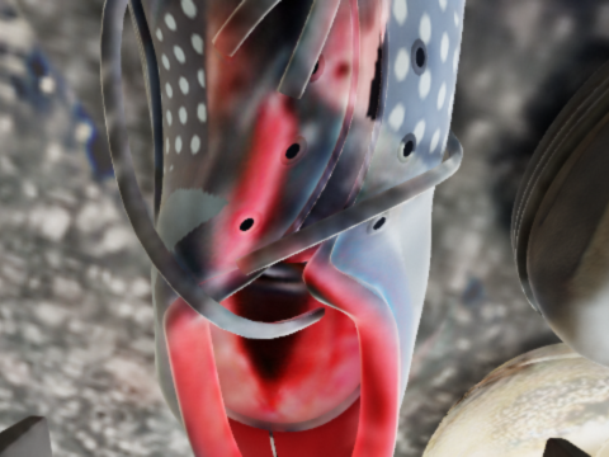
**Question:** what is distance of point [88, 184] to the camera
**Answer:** about 20.4 centimeters

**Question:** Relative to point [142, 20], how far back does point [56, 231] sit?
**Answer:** about 5.3 centimeters

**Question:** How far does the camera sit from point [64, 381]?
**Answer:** about 24.7 centimeters

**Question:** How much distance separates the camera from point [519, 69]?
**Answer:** about 17.3 centimeters

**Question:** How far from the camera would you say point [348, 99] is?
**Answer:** about 12.0 centimeters

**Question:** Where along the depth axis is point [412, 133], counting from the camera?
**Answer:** about 12.6 centimeters

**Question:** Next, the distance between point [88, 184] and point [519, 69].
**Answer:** about 14.3 centimeters

